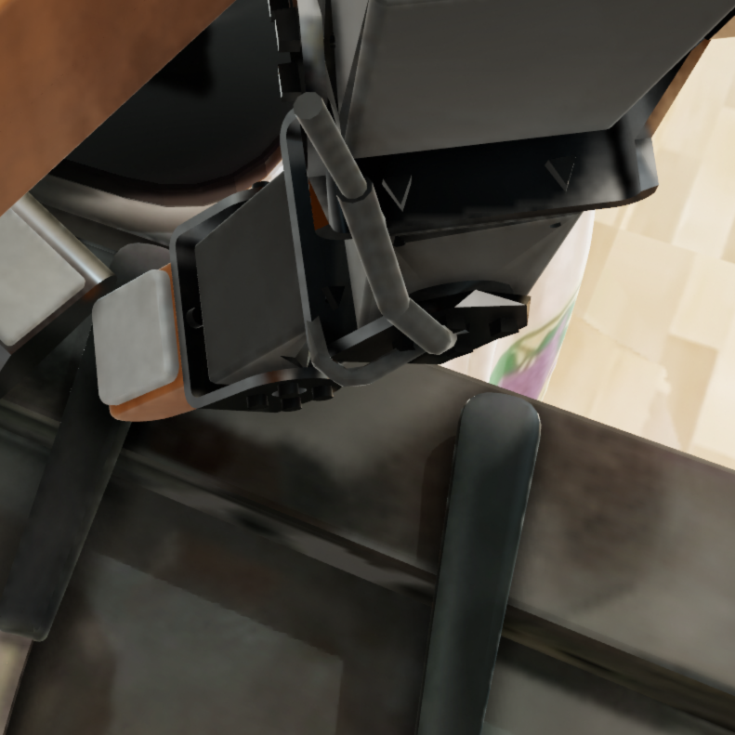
Q: From the camera's viewpoint, is pixel (536, 284) closer in than pixel (387, 623)?
A: Nope.
Q: Tell me the distance from the camera to the spoon at (81, 451). Give it in meters.
A: 0.219
Q: At what distance from the camera does pixel (191, 621) appear? Give it in meters.
A: 0.224
Q: What's the range from the camera to pixel (274, 373)? Give it in meters.
A: 0.171
Q: I want to know how far pixel (42, 247) is from the camera. Give it in meters.
A: 0.201
Q: Estimate the distance that separates the spoon at (81, 451) and pixel (488, 402). Give it in meters.
A: 0.091
Q: Camera-to-pixel (35, 70) range? Give it in meters.
A: 0.092
Q: Could you check if pixel (488, 402) is closer to the camera than 0.4 m?
A: Yep.
